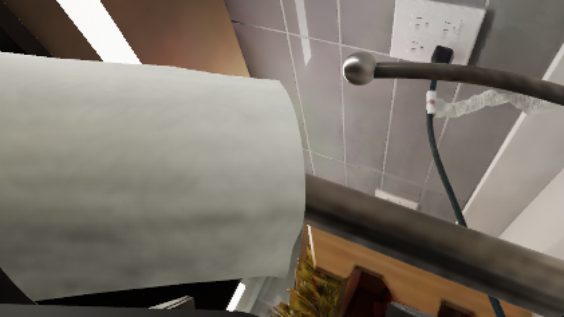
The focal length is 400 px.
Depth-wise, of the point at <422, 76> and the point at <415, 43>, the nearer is the point at <422, 76>.
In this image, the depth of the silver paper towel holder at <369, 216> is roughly 0.183 metres.
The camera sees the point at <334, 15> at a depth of 0.630 metres.
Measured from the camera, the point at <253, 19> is 0.725 metres away.
